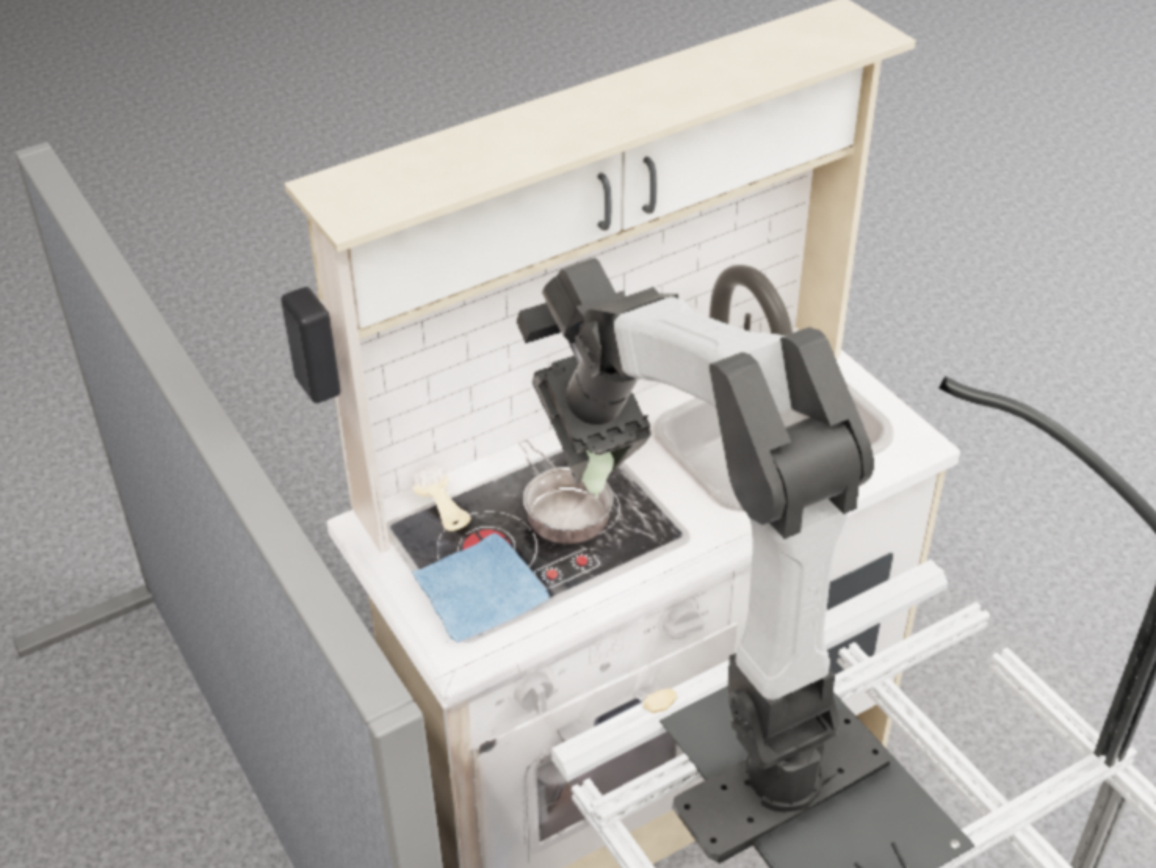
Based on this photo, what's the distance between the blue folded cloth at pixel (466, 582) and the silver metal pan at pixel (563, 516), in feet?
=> 0.5
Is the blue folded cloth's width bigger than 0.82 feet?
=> no
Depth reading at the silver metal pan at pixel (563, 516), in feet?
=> 5.4
